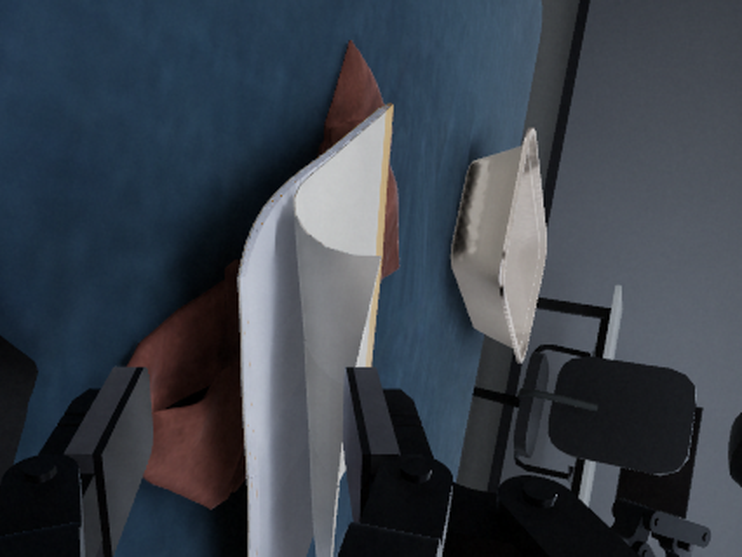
the beige container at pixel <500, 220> lateral side vs the fingertips ... Right.
fingertip-to-white paper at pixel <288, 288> distance ... 10cm.
end effector to the beige container axial ... 36cm.
fingertips → the spot at pixel <368, 25> ... 25cm.
wrist frame vert delta from the tool axis to the spot at pixel <328, 53> ... 7cm up.
fingertip distance (the spot at pixel <486, 197>) ... 41cm.
